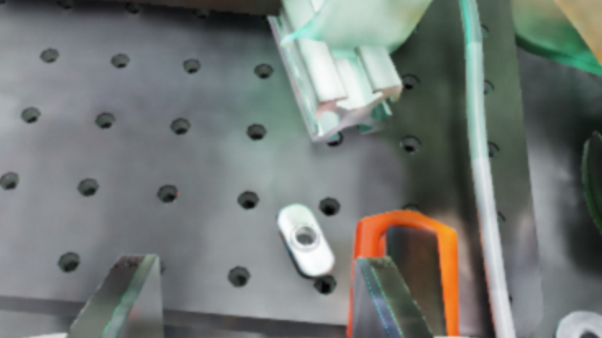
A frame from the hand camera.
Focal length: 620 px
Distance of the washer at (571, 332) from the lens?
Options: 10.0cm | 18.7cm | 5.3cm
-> 18.7cm
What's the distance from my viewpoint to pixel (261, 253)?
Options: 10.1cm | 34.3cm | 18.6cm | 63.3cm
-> 18.6cm
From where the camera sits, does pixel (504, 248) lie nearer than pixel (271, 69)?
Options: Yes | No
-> Yes
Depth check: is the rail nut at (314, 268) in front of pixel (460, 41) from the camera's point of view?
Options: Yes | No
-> Yes
